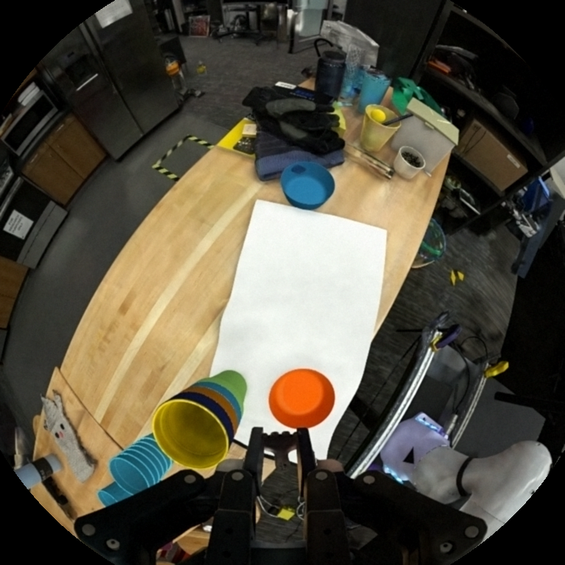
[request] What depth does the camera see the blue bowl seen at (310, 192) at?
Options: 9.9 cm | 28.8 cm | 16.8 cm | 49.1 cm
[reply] 49.1 cm
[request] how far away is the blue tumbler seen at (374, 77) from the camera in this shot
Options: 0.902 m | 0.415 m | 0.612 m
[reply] 0.415 m
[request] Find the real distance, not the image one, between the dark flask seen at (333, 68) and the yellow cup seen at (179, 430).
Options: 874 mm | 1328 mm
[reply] 874 mm
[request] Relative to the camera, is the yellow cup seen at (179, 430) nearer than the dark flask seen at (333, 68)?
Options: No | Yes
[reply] Yes
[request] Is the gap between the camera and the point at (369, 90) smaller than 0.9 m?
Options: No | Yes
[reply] Yes
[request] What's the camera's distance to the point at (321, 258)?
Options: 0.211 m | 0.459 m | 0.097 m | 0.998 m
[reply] 0.459 m
